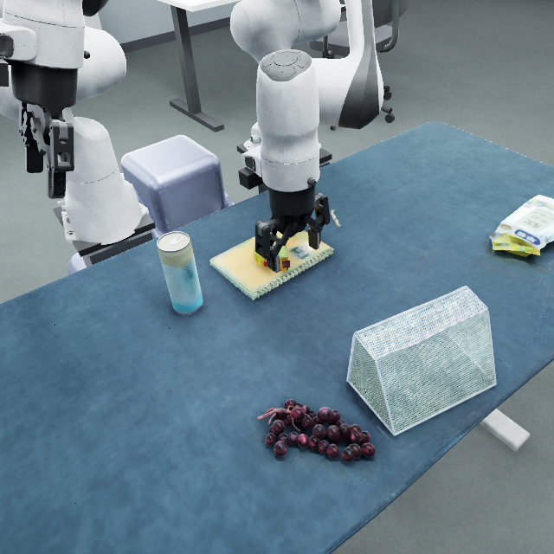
Can you estimate how far the surface at (242, 202) is from the mesh container @ (454, 324), in centimeters? Just the number.
61.4
If you stretched a string from the surface at (14, 531) straight to the surface at (543, 197), how long would it be, in centimeters? Just the number.
109.8
Is the surface at (370, 201) nearer the camera than the mesh container @ (454, 324), or is it the reverse?
mesh container @ (454, 324)
Please tell me the depth of the surface at (14, 531) as seen from the camera. Use centimeters. Just the number.
61.9
whats closer to the camera the surface at (66, 83) or the surface at (242, 202)
surface at (66, 83)
Identify whichever of the surface at (10, 384) and the surface at (539, 177) lies farther from the camera.
surface at (539, 177)
